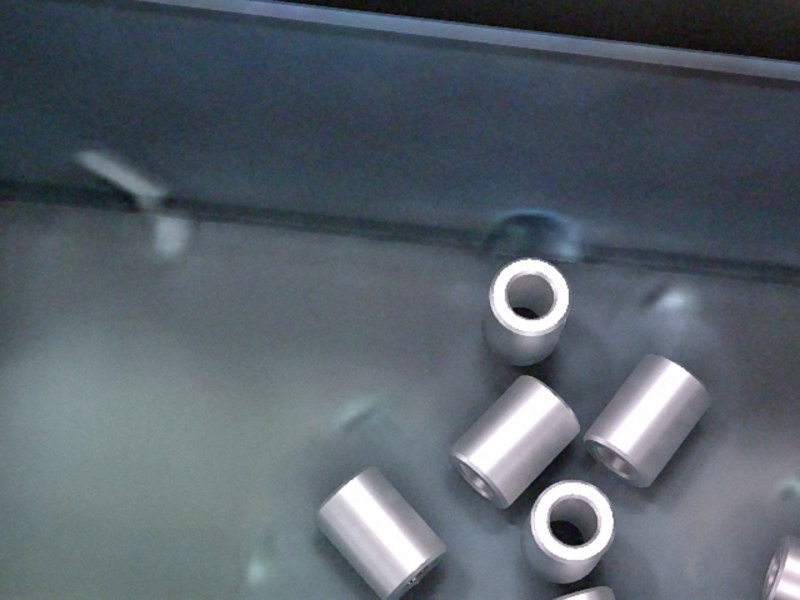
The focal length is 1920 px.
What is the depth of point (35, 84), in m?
0.345
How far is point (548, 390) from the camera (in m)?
0.352
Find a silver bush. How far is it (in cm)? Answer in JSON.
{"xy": [368, 534], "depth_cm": 34.3}
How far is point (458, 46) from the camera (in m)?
0.323
